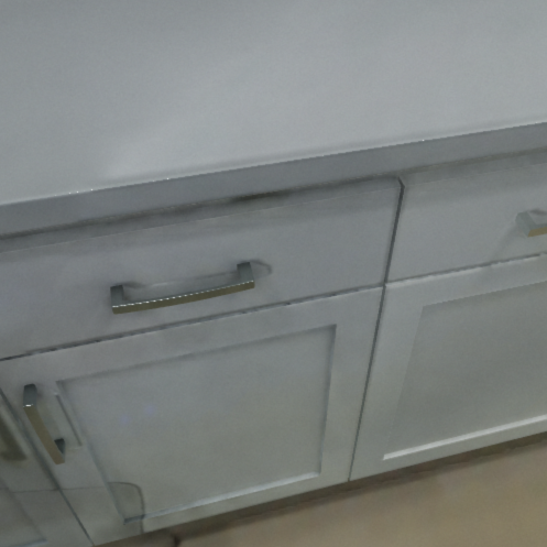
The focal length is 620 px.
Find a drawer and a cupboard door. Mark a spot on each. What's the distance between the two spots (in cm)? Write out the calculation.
Drawer: pixel (120, 287), depth: about 65.4 cm
Cupboard door: pixel (195, 426), depth: about 91.8 cm
Gap in the image plane: about 24.1 cm
Depth gap = 91.8 - 65.4 = 26.4 cm
Total distance = sqrt(gap in the image plane^2 + depth gap^2) = sqrt(24.1^2 + 26.4^2) = 35.7 cm
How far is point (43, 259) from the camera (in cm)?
60.7
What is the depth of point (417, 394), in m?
1.027
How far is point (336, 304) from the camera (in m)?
0.780
